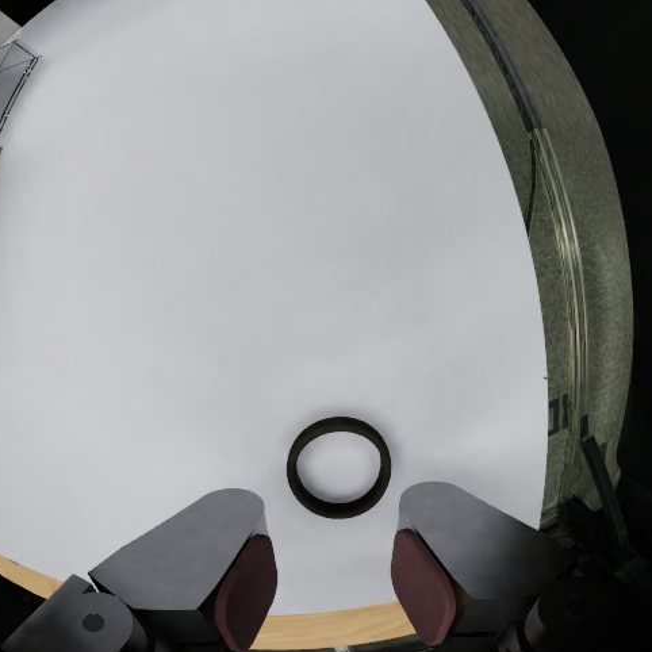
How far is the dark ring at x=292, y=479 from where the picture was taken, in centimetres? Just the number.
11.5
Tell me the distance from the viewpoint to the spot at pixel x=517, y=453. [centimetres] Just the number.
12.4
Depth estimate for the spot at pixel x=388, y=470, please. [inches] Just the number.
4.5
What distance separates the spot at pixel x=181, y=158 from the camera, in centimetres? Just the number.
11.0
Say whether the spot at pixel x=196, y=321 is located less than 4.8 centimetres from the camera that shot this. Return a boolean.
False
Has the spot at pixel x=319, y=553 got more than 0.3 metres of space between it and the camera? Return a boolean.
False
